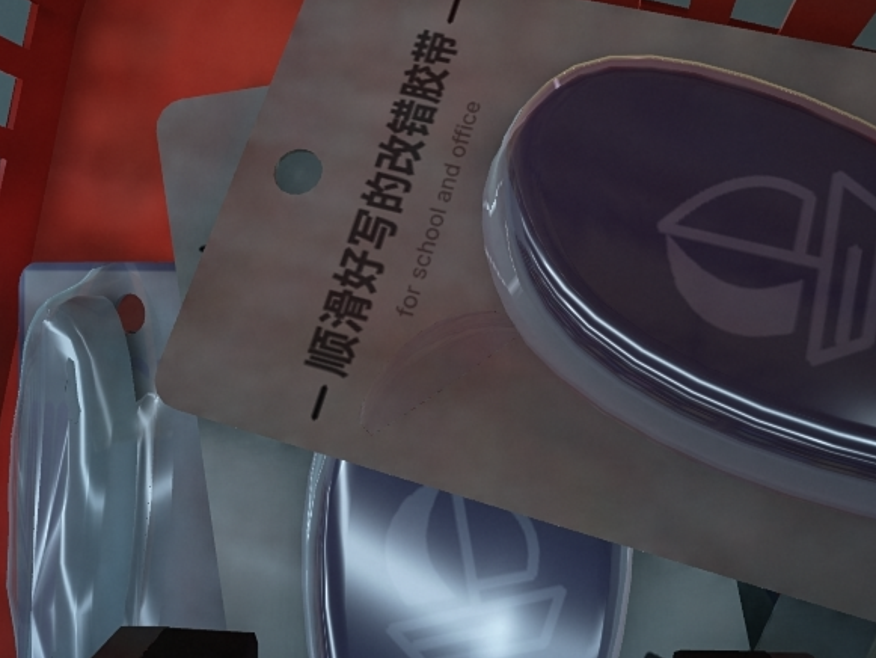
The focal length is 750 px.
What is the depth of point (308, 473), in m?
0.11
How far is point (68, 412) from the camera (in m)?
0.12
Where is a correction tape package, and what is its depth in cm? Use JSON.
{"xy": [766, 319], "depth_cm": 8.1}
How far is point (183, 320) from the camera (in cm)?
10.3
